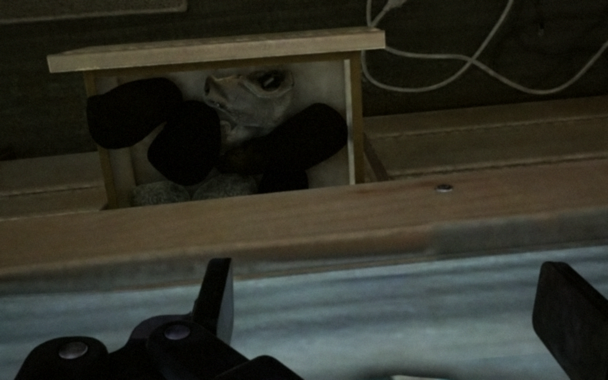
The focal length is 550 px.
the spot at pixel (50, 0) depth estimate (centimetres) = 122.7
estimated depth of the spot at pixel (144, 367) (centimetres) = 10.8
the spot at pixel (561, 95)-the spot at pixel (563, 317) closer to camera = spot at pixel (563, 317)
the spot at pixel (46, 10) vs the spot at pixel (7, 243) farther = spot at pixel (46, 10)
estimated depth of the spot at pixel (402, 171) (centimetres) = 90.7
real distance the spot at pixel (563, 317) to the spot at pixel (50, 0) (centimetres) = 133.1
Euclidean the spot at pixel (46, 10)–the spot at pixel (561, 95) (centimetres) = 119.9
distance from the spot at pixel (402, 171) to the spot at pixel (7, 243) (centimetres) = 60.8
